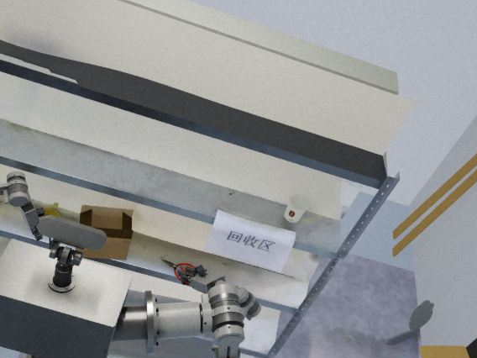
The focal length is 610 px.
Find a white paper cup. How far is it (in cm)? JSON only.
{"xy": [292, 209], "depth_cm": 218.2}
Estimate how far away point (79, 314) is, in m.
1.482
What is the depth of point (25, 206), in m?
2.122
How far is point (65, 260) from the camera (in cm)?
143.1
